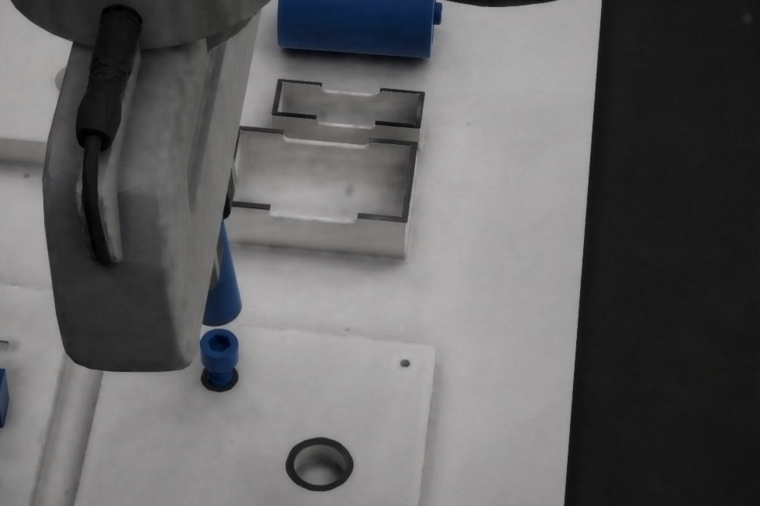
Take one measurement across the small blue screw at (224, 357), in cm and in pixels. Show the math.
Real size ≈ 1.3 cm
Opposite edges: (200, 357), (238, 357)
Apparent size = 238 − 200 = 38 px
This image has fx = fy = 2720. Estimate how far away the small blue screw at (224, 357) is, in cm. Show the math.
Depth = focal length × real size / apparent size = 2720 × 1.3 / 38 = 93.1 cm
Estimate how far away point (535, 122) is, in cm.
100.5
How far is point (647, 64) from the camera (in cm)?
103.5
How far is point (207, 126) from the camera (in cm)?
76.7
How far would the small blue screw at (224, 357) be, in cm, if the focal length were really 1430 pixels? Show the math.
Depth = focal length × real size / apparent size = 1430 × 1.3 / 38 = 48.9 cm
